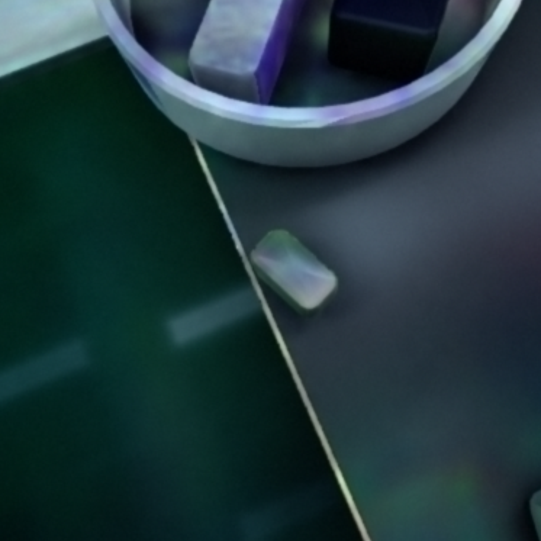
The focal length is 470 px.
[request] The surface at [150, 443] to the surface at [415, 221], how far in cm? No need to be exact. Just the number.
[reply] 11
[request] Give me the range from the camera to the surface at [150, 443]. Measure in cm. No need to be exact. Just the number.
[reply] 16
[request] The surface at [126, 203] or the surface at [373, 482]: which one is nearer the camera?
[reply] surface at [373, 482]
[request] Tell me the distance from the camera to the surface at [112, 76]. Measure in cm. No need to be exact. Just the number.
[reply] 19
[request] Depth check: is the surface at [18, 518] in front of the surface at [382, 184] from the camera's point of view? Return a boolean.
[reply] False
[request] Checking: how far is the surface at [415, 221] from my camera right now in cm? No need to be exact. Just the number.
[reply] 10
